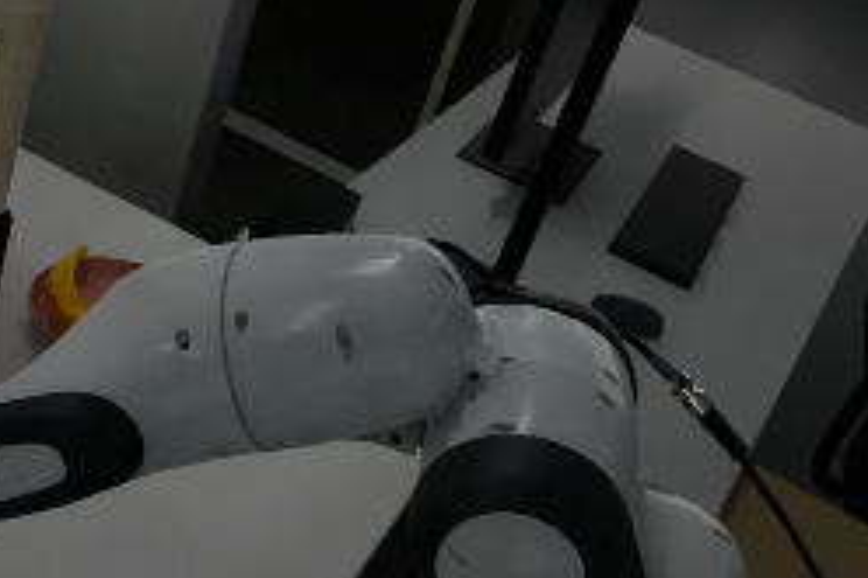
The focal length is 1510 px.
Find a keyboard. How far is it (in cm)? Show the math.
Pixel: (684, 229)
Endpoints: (641, 196), (716, 234)
Span in pixels = sqrt((716 - 641)^2 + (234 - 196)^2) = 84 px
True span: about 12.8 cm
Depth = focal length * true span / span in pixels = 1510 * 12.8 / 84 = 230.1 cm
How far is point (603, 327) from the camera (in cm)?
81.6
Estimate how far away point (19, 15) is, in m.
1.254
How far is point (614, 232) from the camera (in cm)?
224.4
